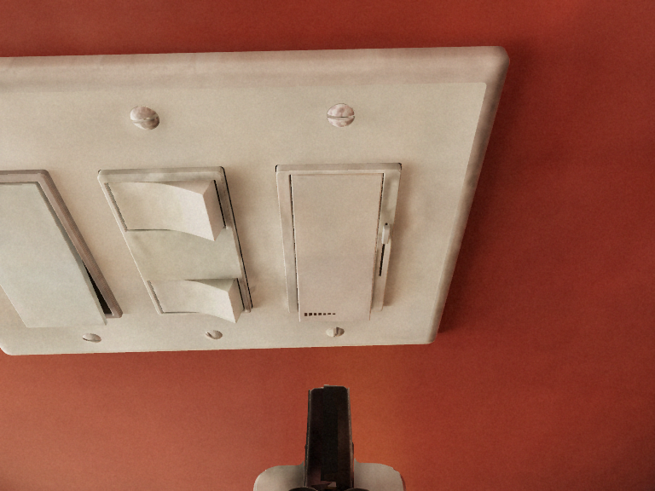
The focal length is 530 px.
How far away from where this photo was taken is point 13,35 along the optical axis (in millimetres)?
118

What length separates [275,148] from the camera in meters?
0.134

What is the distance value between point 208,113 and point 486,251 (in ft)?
0.332

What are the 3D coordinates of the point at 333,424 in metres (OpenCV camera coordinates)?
(0.001, 0.046, 0.136)

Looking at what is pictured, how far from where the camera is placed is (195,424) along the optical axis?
27.5 centimetres

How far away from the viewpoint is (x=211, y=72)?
0.119 metres

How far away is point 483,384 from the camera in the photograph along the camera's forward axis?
0.815 feet

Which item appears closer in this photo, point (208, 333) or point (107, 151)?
point (107, 151)

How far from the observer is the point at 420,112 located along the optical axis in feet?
0.418

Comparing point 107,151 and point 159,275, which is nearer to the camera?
point 107,151

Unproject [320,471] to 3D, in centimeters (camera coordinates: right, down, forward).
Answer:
(-0.2, 5.2, 12.2)

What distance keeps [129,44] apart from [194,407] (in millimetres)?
188

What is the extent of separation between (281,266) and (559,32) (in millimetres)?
100

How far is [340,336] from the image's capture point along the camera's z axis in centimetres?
20.1

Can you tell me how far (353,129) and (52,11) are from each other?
7.1 cm

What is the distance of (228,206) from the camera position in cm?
14.7

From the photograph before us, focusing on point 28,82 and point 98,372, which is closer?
point 28,82
